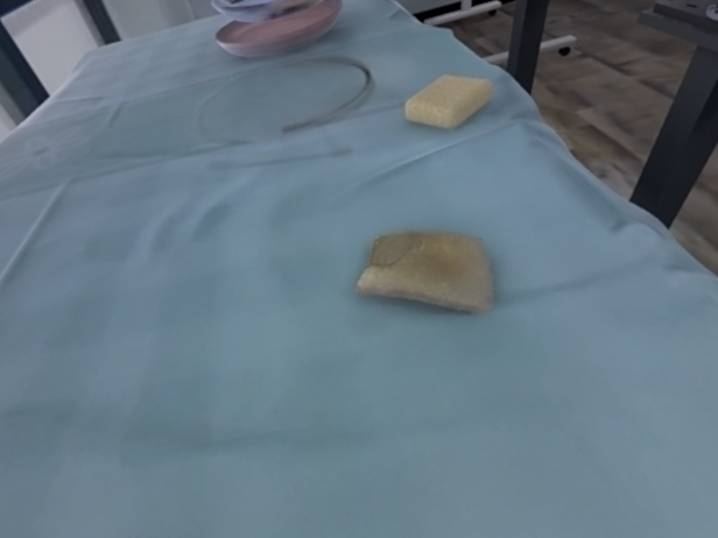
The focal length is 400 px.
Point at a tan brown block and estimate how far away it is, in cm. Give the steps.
Position in the image: (464, 268)
Edge pixels: (369, 257), (494, 277)
Apparent size = √((494 − 369)² + (277 − 257)²) = 127 px
Actual size ≈ 8.6 cm
Depth = focal length × actual size ÷ apparent size = 400 × 8.6 ÷ 127 = 27.1 cm
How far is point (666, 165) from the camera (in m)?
0.543
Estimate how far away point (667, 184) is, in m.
0.552
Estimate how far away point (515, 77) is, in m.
0.875
